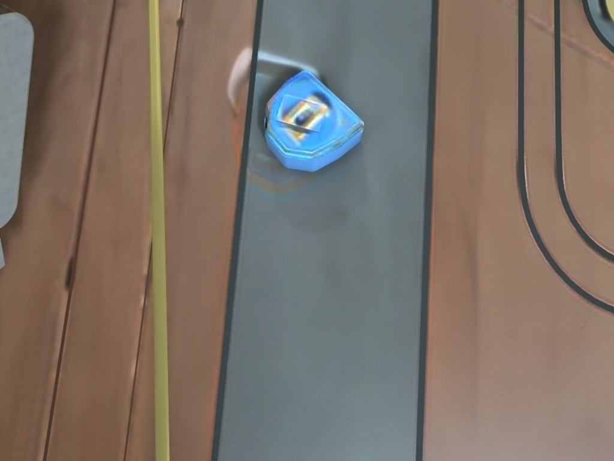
Input: Could you estimate how far the long gold strip at (160, 227) is from the camera in cm? Number only.
Output: 41.2
Input: Tell me the distance between the camera and the spot at (503, 35). I need it in cm. Number only.
Output: 43.9
Input: Report the depth value at the blue tape measure at (298, 143). I need it in cm. Number only.
Output: 39.1
Input: From this vantage point, how far off is the spot at (57, 38) in cm? Number only.
Output: 44.5
Input: If I'm looking through this camera, how far away is the spot at (235, 90) in cm? Number only.
Output: 43.4
Input: For the log: distance between the long gold strip at (160, 227) and the blue tape measure at (298, 143) in cm? Number only.
Output: 11.6
Input: How much is the distance from the spot at (503, 35) to the spot at (558, 196) in cm? Number only.
Output: 12.9
